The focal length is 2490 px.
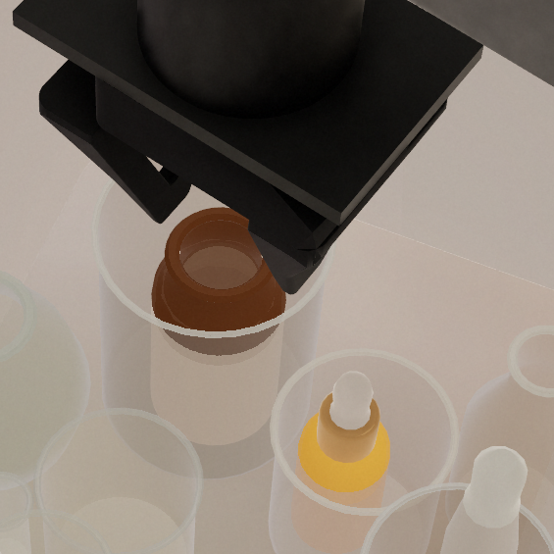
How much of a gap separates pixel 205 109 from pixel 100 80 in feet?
0.101

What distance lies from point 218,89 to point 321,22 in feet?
0.110

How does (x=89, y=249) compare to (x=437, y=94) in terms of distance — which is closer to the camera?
(x=437, y=94)

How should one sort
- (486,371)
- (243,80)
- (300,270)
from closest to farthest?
(243,80) < (300,270) < (486,371)

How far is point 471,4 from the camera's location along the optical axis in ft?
1.669

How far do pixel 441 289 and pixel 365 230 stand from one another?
34 millimetres

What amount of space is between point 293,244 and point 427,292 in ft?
0.675

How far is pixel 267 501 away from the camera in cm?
78.9

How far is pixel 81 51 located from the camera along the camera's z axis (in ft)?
2.065

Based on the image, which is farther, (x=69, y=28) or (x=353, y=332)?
(x=353, y=332)

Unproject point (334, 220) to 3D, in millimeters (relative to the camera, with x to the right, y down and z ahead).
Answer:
(14, -14, 612)

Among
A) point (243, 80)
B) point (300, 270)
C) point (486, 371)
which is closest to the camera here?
point (243, 80)

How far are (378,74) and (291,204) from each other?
1.58 inches

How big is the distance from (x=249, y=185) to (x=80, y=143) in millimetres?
57

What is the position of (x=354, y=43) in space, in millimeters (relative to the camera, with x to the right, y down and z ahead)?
(19, -58, 623)

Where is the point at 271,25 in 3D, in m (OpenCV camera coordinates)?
(-0.001, -0.059, 0.590)

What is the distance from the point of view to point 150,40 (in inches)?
24.33

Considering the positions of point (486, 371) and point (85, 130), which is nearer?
point (85, 130)

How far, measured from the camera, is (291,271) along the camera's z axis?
663 millimetres

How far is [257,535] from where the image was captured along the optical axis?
783mm

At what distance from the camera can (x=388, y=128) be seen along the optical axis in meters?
0.622

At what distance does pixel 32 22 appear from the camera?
24.94 inches

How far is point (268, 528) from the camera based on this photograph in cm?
78.4
